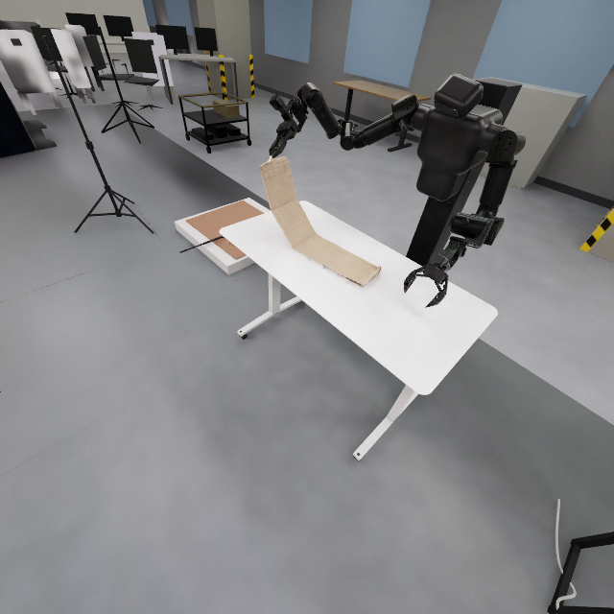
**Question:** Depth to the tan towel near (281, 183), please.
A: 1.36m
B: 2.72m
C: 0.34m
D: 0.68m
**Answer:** A: 1.36m

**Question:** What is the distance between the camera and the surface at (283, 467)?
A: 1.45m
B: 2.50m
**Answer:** A: 1.45m

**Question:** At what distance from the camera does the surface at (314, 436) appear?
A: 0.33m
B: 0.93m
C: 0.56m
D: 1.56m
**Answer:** D: 1.56m

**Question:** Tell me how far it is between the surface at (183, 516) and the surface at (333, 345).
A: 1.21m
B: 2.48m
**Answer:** A: 1.21m

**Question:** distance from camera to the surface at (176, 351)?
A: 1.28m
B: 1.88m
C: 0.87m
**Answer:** B: 1.88m

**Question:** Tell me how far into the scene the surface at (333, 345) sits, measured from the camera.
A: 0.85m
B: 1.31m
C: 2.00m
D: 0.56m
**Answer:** C: 2.00m

